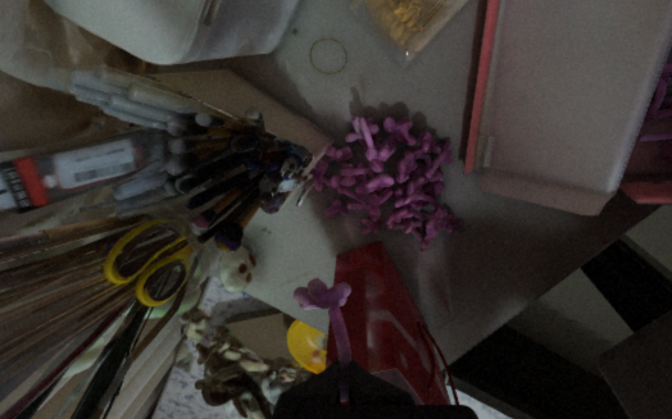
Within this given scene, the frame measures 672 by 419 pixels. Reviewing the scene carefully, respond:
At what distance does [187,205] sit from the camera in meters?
0.28

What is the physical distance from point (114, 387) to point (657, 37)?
509 millimetres

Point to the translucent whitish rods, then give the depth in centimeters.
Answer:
[153,100], 23.2 centimeters

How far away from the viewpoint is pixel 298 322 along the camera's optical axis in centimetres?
70.8

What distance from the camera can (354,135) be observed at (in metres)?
0.37

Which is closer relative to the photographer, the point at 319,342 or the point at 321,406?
the point at 321,406

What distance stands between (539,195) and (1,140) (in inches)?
18.13

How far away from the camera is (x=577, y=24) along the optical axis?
0.876 ft

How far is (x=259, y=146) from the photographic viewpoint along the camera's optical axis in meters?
0.28

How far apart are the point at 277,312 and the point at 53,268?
0.60 m

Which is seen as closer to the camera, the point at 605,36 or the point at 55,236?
the point at 55,236

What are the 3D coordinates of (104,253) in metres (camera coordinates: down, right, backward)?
(0.038, -0.194, -0.257)

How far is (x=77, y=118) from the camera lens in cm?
26.4

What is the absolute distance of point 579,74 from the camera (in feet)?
0.91

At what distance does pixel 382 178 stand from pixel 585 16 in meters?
0.22

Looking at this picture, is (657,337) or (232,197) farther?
(657,337)

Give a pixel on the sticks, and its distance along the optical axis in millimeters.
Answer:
(9, 359), 184 millimeters

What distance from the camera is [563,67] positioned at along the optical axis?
0.928 feet

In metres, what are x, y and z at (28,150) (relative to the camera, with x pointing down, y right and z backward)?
(-0.038, -0.205, -0.209)
